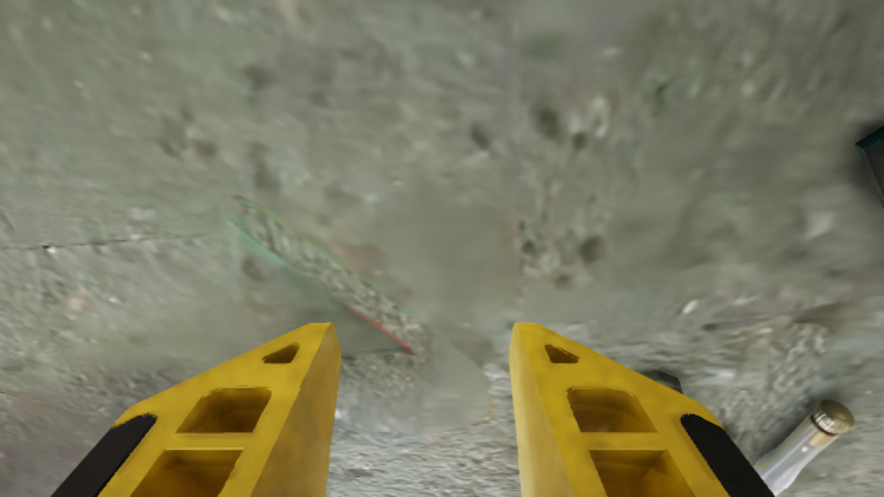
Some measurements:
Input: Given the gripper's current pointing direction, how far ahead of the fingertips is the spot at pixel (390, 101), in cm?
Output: around 7.4 cm
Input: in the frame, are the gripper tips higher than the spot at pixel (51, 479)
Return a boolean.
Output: true
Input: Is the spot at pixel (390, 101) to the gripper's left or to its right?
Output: left
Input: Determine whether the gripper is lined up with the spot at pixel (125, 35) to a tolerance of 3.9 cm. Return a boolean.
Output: false
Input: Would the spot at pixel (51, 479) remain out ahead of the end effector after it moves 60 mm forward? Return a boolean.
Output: false
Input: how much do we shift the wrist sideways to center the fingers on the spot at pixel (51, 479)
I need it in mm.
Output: 226 mm left
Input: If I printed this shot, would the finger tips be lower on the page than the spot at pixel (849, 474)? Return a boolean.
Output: false
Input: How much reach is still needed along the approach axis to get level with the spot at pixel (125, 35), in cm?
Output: around 7.7 cm
